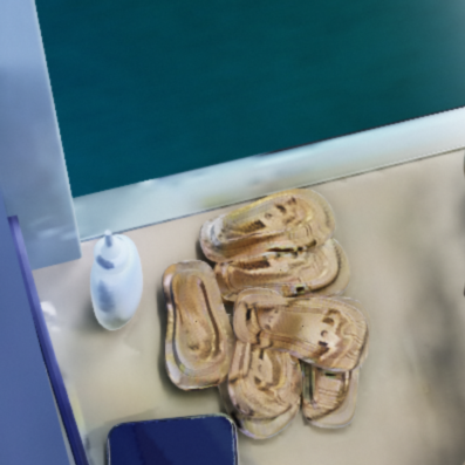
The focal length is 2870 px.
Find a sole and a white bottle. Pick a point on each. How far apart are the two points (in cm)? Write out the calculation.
Sole: at (293, 218), depth ≈ 177.5 cm
White bottle: at (109, 299), depth ≈ 171.5 cm
Gap across the image ≈ 12.0 cm
Depth gap = 177.5 - 171.5 = 6.0 cm
Straight-line distance = √(gap across the image² + depth gap²) = √(12.0² + 6.0²) = 13.4 cm
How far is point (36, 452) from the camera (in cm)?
143.1
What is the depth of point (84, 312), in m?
1.764
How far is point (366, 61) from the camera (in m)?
1.830
